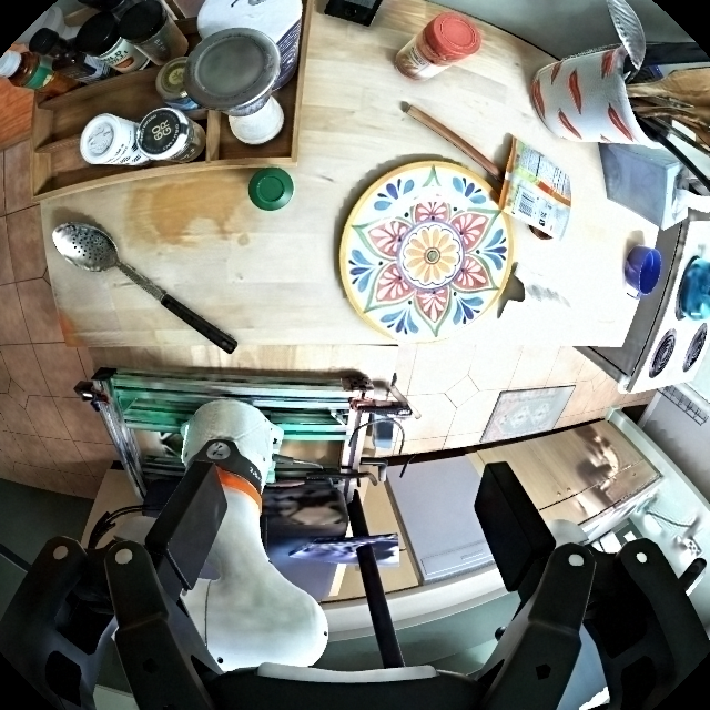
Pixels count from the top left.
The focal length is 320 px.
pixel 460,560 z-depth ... 129.9 cm
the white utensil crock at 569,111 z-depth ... 27.2 cm
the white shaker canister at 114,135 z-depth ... 18.1 cm
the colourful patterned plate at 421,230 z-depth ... 40.1 cm
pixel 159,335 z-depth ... 40.6 cm
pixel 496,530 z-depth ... 7.7 cm
